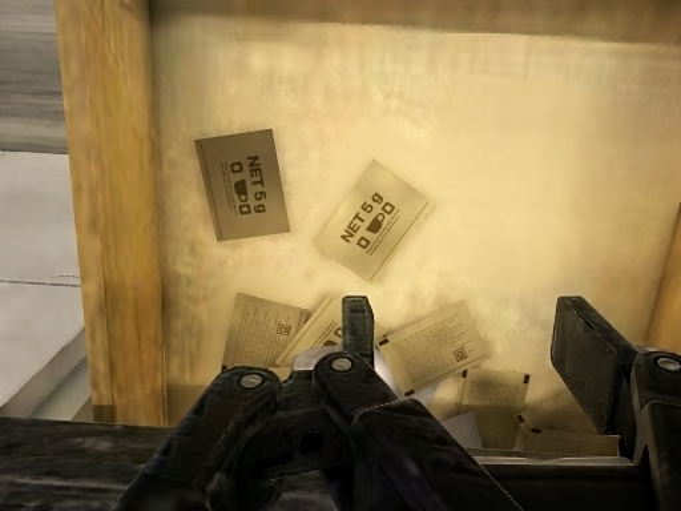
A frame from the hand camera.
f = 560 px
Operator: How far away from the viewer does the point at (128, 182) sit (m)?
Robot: Approx. 0.289 metres
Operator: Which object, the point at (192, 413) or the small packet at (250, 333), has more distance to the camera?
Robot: The small packet at (250, 333)
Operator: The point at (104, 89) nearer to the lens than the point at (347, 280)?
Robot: Yes
